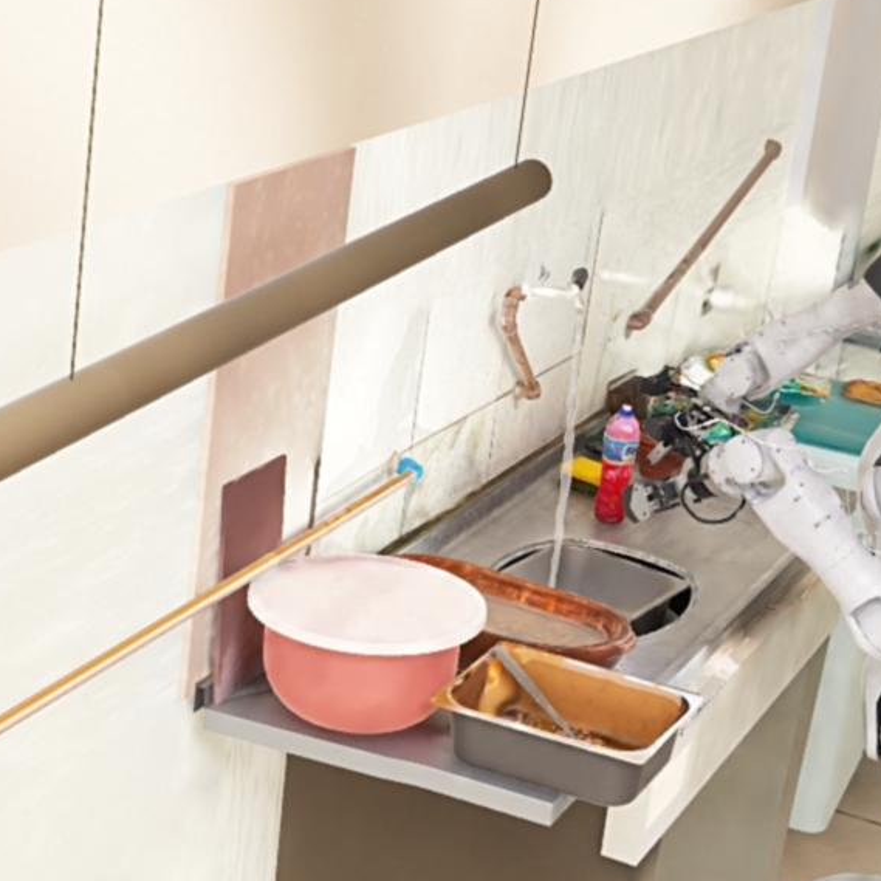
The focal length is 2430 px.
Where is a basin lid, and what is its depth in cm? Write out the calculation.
Location: (339, 586)
Edges: (247, 595), (485, 613)
Size in pixels = √((485 - 247)² + (613 - 595)²) = 239 px
Physical size ≈ 34.7 cm
Depth = focal length · physical size / size in pixels = 2430 · 34.7 / 239 = 352.8 cm
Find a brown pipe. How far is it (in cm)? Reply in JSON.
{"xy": [54, 691], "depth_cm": 311.4}
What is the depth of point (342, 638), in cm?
339.5
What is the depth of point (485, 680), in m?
3.589
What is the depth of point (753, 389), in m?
4.426
